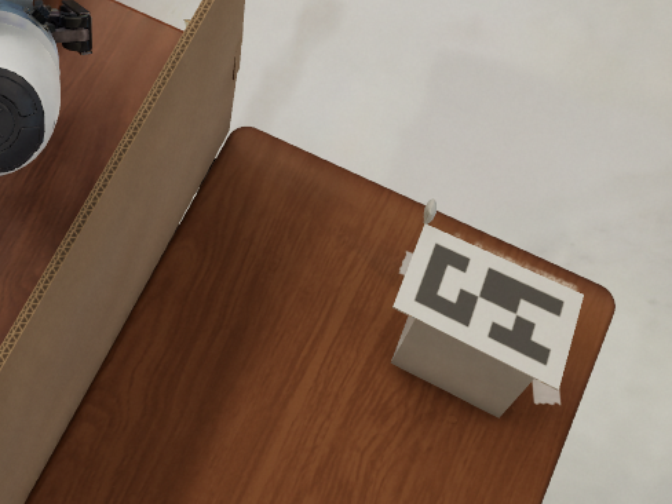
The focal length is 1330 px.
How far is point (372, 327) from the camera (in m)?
1.217
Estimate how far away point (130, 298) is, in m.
1.194
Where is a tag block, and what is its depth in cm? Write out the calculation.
Pixel: (506, 342)
Endpoints: (405, 277), (565, 359)
Span in pixels = sqrt((565 - 405)**2 + (359 - 277)**2) = 180 px
Real span ~ 14.6 cm
Distance = focal length * real span / span in pixels = 1330 * 14.6 / 180 = 107.9 cm
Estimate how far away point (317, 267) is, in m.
1.239
